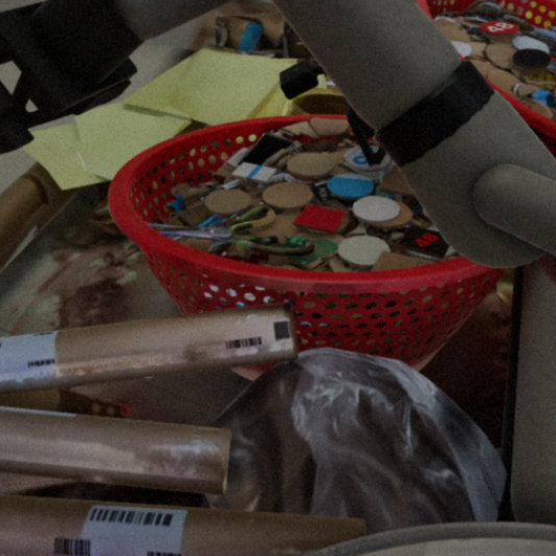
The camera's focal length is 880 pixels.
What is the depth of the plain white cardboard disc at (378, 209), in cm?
99.2
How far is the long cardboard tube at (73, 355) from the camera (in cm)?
77.4
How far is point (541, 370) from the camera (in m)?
0.744
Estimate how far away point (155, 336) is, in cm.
78.1
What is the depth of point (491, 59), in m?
1.265
